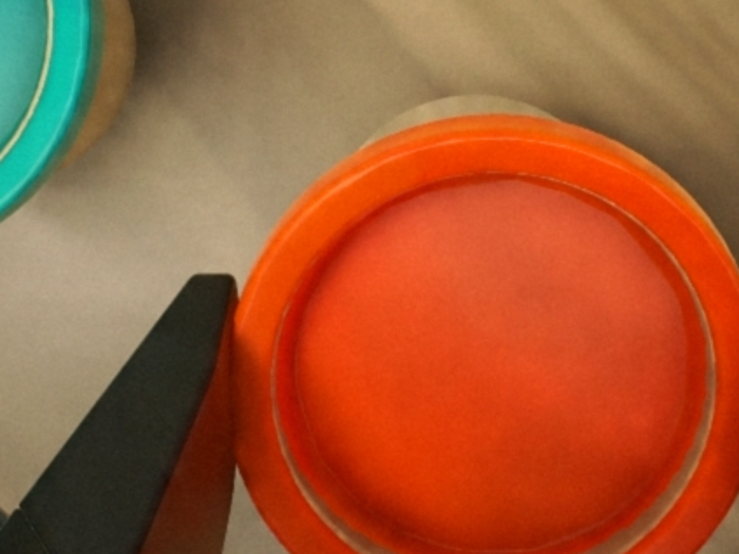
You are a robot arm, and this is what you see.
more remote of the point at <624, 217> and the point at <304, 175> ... the point at <304, 175>
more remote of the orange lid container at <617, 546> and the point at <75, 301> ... the point at <75, 301>
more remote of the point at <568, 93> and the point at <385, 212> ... the point at <568, 93>
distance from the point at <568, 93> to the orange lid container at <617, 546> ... 3.1 inches
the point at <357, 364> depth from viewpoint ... 5.8 inches
